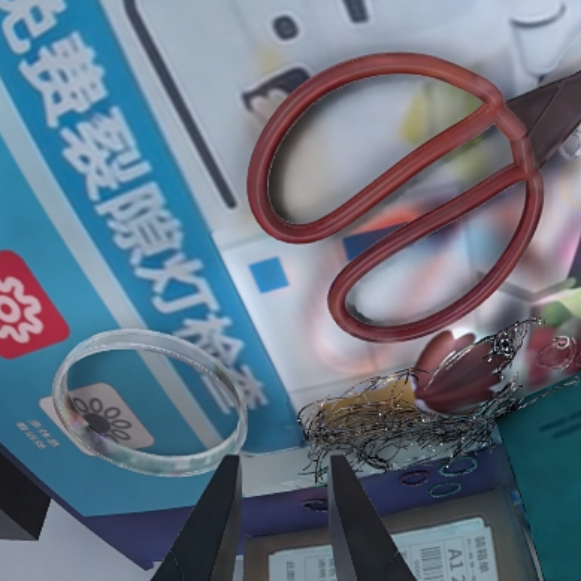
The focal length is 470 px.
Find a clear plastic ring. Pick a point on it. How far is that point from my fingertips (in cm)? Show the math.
Where the fingertips would meet: at (284, 465), depth: about 12.7 cm
Clear plastic ring: at (179, 387), depth: about 19.4 cm
Ahead = object depth - fingertip depth = 19.4 - 12.7 = 6.7 cm
Right of the fingertips: about -4.5 cm
Down from the fingertips: about -1.5 cm
Total distance = sqrt(ahead^2 + right^2 + down^2) = sqrt(6.7^2 + (-4.5)^2 + (-1.5)^2) = 8.2 cm
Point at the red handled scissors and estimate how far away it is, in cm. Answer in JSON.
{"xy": [556, 114], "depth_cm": 11.6}
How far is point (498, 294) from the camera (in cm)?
16.6
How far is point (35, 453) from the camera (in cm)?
23.8
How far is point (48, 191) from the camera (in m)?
0.140
